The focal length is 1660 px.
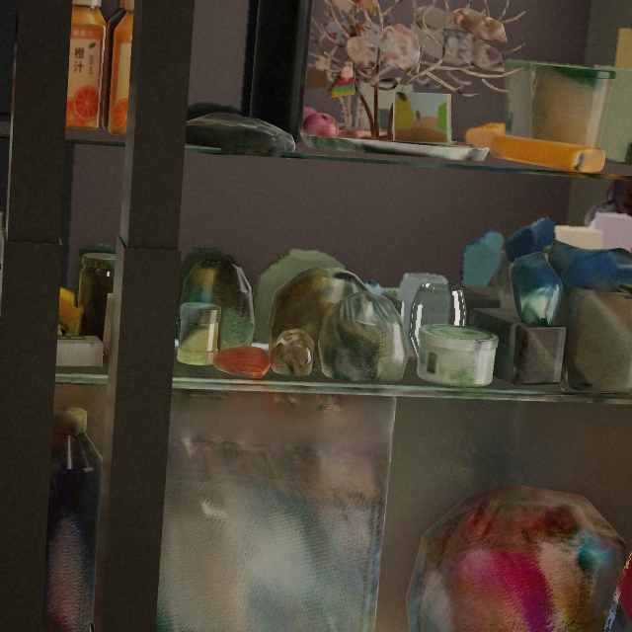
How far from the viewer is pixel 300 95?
78.22 inches

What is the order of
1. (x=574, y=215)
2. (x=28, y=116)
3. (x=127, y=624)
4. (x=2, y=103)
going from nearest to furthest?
(x=28, y=116) < (x=127, y=624) < (x=2, y=103) < (x=574, y=215)

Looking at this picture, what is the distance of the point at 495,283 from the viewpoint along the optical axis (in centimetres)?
214.6

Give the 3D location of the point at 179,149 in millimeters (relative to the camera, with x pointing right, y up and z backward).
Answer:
(-108, 132, -1309)

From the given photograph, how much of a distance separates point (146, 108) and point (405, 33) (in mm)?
739

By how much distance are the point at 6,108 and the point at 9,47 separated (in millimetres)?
71

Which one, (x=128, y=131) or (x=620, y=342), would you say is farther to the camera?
(x=620, y=342)

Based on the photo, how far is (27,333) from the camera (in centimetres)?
131.1

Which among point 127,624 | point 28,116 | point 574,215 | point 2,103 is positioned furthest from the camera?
point 574,215

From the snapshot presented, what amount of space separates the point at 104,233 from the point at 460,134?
18.36 inches

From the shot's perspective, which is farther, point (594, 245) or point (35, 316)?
point (594, 245)

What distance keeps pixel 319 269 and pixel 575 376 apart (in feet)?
1.103

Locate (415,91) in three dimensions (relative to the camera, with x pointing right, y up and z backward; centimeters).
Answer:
(12.4, 28.2, -207.5)

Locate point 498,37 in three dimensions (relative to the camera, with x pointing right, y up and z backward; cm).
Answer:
(22.0, 33.6, -199.6)

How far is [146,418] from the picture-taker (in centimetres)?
134.4

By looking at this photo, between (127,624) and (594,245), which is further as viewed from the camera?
(594,245)

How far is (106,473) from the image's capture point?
4.544 feet

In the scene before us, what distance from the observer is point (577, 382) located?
2.004 m

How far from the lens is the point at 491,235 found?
2.132m

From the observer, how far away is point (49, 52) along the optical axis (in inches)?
50.19

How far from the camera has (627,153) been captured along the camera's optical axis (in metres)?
2.148

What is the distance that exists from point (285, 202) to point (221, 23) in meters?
0.235

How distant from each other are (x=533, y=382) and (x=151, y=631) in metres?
0.776
